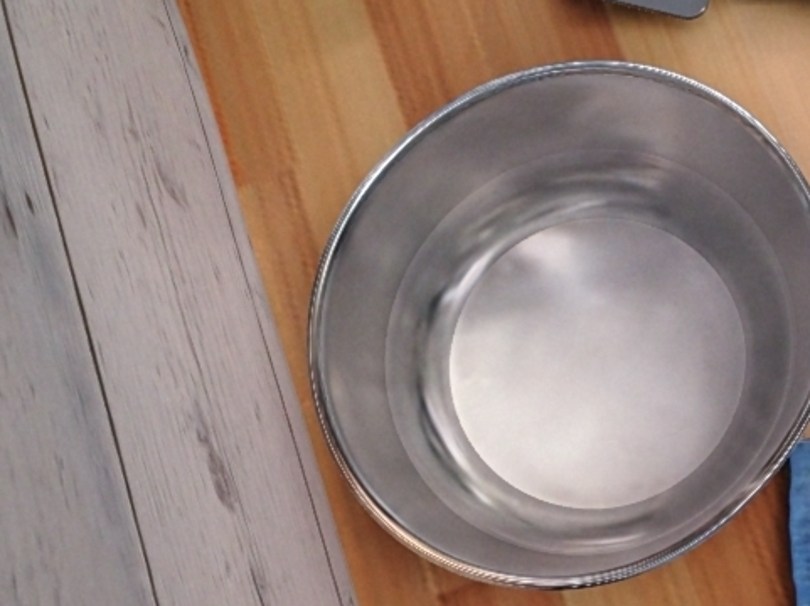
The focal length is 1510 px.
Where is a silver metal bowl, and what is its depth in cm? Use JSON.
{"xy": [637, 377], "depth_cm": 36.8}
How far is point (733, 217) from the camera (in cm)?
36.5
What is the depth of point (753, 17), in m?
0.39
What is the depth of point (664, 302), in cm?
37.2
